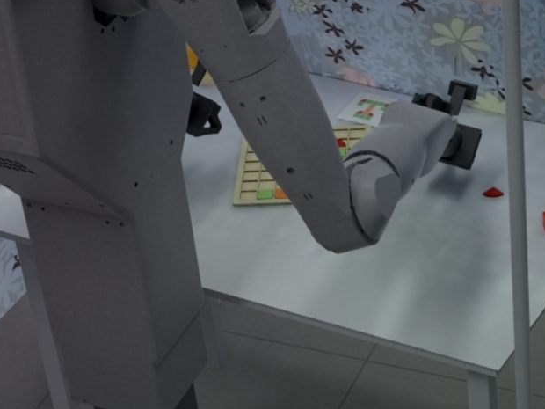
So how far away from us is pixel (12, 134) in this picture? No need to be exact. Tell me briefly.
Looks like 2.4 m.

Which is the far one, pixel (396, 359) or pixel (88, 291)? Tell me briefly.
Pixel (396, 359), I'd say.

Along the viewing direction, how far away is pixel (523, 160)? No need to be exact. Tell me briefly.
2.4 m from the camera.

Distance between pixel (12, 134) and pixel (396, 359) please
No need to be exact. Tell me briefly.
1.7 m

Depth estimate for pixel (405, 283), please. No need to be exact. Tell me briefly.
Close to 3.0 m.

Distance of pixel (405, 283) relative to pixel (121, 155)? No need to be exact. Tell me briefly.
~0.6 m

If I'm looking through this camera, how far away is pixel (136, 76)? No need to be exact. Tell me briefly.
Approximately 2.6 m.

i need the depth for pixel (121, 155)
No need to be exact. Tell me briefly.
I'd say 2.6 m.

